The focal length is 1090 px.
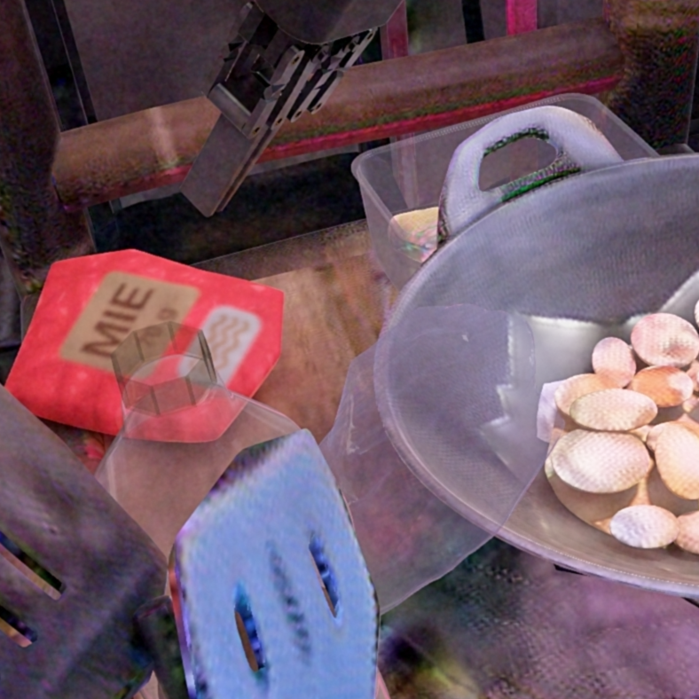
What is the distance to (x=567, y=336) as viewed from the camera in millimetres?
613

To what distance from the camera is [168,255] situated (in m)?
1.019

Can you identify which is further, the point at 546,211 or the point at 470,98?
the point at 470,98

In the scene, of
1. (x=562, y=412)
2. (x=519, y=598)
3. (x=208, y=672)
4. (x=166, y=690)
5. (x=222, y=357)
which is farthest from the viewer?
(x=222, y=357)

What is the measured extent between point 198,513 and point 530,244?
1.475 ft

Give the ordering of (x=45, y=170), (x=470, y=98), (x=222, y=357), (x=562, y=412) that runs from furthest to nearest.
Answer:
(x=470, y=98), (x=45, y=170), (x=222, y=357), (x=562, y=412)

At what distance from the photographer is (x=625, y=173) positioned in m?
0.630

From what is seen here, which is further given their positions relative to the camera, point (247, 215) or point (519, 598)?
point (247, 215)

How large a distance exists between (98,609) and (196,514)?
42 millimetres

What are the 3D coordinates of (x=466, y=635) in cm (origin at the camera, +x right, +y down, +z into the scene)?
(5.3, 12.9, 49.0)

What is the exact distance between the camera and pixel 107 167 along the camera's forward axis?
71.8 centimetres

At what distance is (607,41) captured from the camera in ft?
2.513

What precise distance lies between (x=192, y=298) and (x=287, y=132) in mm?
163

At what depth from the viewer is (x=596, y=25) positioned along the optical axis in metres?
0.771

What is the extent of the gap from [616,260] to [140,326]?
0.909 feet

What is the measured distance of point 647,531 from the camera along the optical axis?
481mm

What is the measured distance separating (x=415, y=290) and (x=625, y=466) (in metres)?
0.147

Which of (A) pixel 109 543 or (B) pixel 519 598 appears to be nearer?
(A) pixel 109 543

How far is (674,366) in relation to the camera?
56.8 centimetres

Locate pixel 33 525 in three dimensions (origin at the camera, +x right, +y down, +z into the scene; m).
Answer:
(-0.068, 0.038, 0.233)

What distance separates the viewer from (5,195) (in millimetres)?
709

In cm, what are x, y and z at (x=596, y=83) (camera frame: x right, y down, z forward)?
(17.4, -18.7, 77.7)

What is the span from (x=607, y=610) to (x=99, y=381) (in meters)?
0.306
